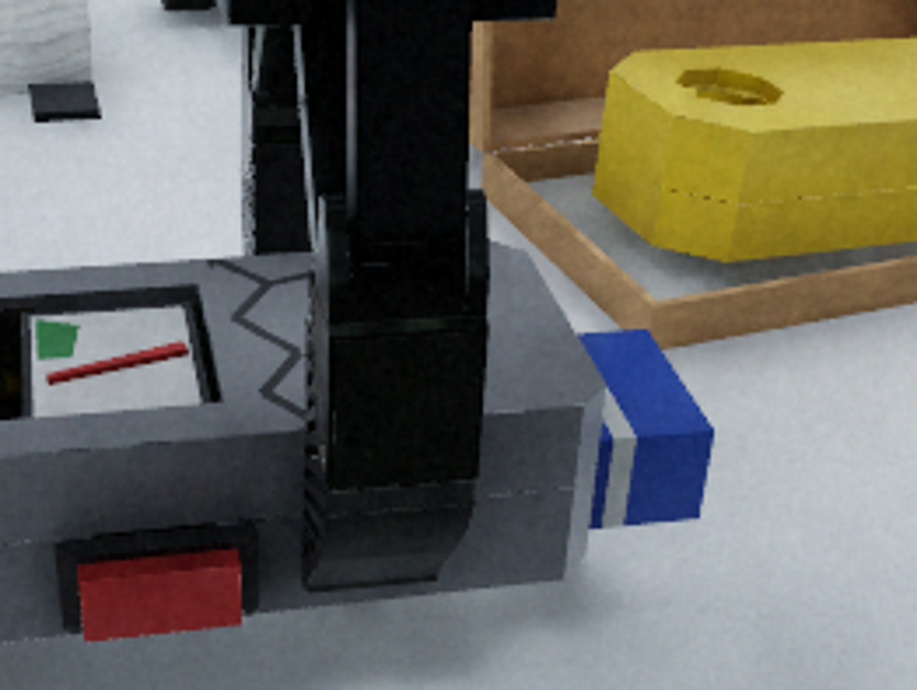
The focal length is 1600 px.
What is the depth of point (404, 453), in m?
0.275
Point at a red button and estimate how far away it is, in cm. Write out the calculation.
Pixel: (211, 583)
Endpoints: (60, 591), (258, 571)
Apparent size = sqrt((258 - 60)^2 + (591 - 571)^2) = 199 px
Real size: about 3.8 cm
Depth = focal length * real size / apparent size = 1600 * 3.8 / 199 = 30.6 cm
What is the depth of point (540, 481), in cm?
32.1
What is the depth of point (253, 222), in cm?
35.8
